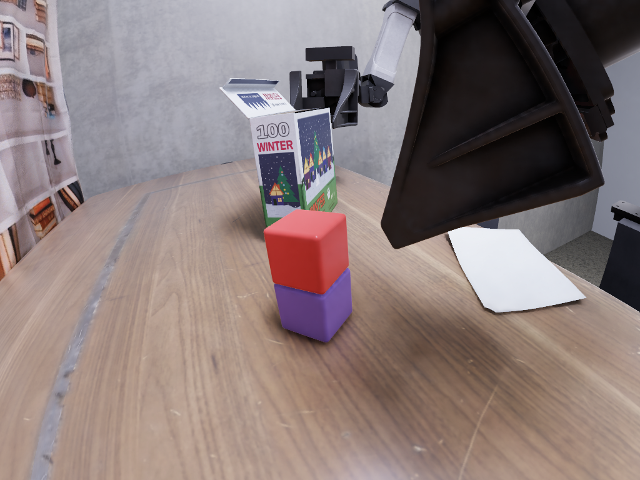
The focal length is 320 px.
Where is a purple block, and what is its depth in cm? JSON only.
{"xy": [297, 318], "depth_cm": 22.0}
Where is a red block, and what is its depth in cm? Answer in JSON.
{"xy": [295, 248], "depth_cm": 19.3}
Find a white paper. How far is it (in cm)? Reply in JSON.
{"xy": [518, 269], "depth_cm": 26.9}
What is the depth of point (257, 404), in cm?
17.1
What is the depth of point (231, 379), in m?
0.191
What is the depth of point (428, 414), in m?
0.153
